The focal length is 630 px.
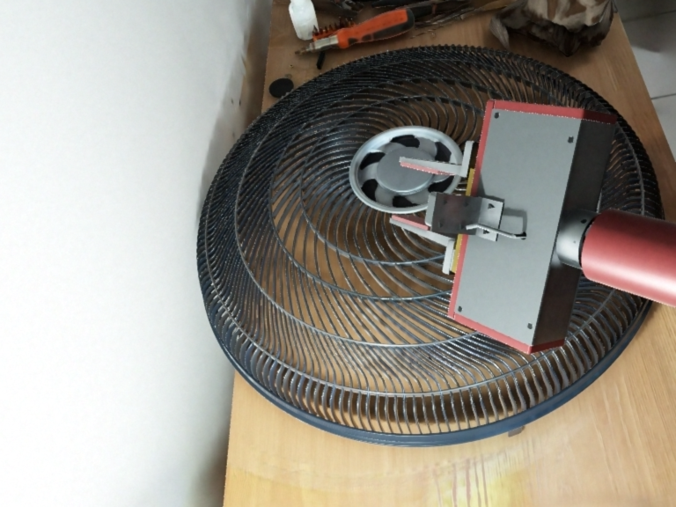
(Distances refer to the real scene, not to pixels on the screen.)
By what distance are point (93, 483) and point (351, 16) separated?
0.781 meters

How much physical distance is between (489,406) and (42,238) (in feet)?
1.453

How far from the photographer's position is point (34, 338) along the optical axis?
49.2 cm

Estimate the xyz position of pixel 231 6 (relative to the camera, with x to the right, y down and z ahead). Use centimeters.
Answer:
(-17.2, -40.1, 102.2)

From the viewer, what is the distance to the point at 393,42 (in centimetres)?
96.9

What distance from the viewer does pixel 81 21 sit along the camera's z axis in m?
0.590

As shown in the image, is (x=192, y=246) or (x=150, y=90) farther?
(x=192, y=246)

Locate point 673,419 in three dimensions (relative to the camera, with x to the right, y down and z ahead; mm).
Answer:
(316, 156, 592)

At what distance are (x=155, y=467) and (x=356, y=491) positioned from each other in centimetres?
21.5

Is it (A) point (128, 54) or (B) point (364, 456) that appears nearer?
(B) point (364, 456)

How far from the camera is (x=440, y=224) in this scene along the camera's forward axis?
432 mm

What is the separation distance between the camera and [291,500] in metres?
0.622

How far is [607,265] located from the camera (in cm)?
37.1

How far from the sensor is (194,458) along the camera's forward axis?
29.76 inches

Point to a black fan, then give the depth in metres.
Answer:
(298, 110), 0.796 metres

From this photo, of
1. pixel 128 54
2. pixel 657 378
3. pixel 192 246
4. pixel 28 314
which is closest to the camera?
pixel 28 314

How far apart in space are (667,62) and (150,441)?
1.866 metres

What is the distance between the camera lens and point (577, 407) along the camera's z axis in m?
0.615
